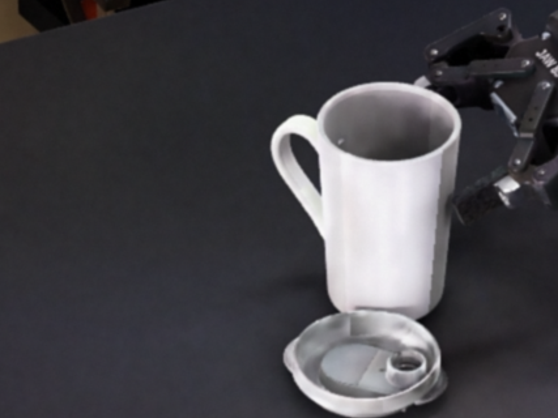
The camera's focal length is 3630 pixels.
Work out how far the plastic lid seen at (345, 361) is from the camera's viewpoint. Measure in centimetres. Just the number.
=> 215
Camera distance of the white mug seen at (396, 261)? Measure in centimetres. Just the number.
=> 216
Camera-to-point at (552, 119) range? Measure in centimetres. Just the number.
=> 216
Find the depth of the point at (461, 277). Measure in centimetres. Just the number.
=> 223
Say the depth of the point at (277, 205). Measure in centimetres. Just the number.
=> 229
